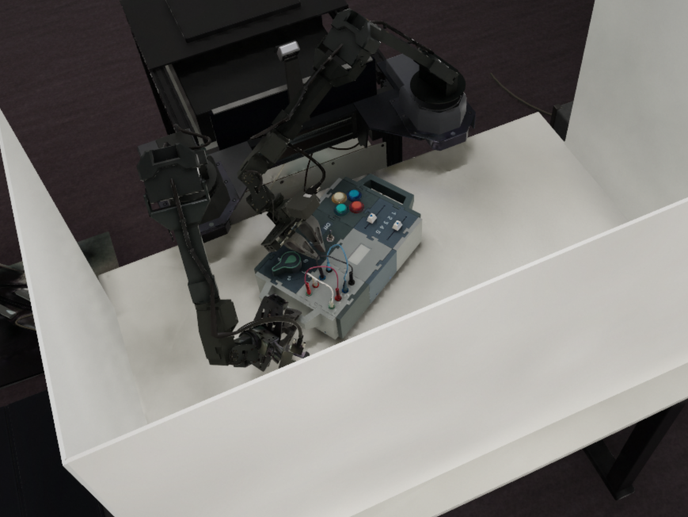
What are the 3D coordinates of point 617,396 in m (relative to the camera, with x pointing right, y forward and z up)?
(0.522, 1.470, -0.264)

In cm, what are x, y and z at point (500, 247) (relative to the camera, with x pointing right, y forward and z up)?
(34.5, 169.5, 2.3)

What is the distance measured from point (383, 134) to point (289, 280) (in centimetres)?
58.9

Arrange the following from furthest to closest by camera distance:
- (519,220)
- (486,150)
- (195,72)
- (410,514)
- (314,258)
(195,72) → (486,150) → (519,220) → (314,258) → (410,514)

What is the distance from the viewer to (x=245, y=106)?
5.638ft

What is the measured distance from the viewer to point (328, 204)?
66.31 inches

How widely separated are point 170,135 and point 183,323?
436 mm

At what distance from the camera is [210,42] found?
6.555 ft

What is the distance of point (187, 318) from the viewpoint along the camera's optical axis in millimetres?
1639

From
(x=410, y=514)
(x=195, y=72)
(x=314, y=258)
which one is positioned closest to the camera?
(x=410, y=514)

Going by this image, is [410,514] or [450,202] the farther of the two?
[450,202]

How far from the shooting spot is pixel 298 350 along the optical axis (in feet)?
4.515

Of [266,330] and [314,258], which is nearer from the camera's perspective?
[266,330]

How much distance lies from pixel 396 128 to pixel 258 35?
0.495 meters

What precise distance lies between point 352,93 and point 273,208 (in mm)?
468

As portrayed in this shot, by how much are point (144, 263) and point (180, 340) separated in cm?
22.9

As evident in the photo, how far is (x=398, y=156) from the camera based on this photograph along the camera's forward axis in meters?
2.079

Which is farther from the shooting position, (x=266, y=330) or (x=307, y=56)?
(x=307, y=56)

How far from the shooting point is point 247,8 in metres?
2.046

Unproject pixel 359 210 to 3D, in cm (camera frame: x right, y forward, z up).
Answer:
(3.4, 166.4, 10.3)

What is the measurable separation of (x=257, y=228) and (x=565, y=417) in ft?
2.576

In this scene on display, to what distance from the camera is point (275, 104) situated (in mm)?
1750

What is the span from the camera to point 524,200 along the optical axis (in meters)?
1.771
